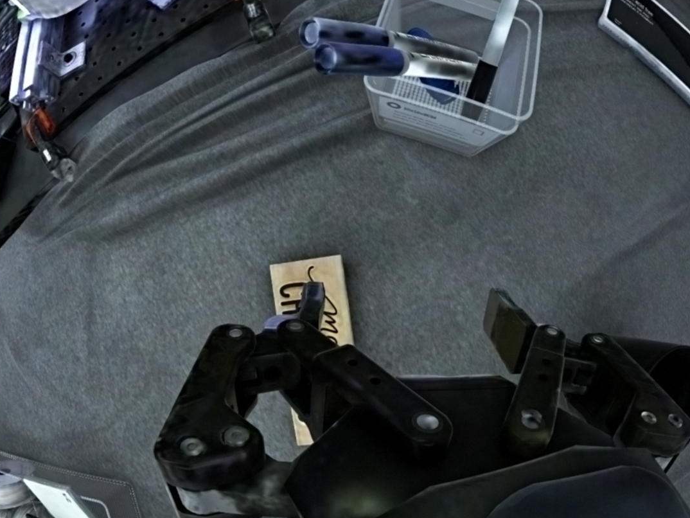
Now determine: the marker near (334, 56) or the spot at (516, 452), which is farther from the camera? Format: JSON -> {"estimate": "marker near (334, 56)"}
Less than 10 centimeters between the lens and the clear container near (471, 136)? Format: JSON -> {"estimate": false}
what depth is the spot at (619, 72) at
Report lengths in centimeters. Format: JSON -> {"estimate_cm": 29.2}
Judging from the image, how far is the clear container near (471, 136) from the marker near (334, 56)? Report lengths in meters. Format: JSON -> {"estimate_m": 0.122}
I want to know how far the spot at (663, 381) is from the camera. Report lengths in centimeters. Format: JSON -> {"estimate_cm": 21.9}
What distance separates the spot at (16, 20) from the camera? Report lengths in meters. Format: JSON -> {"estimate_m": 0.292}
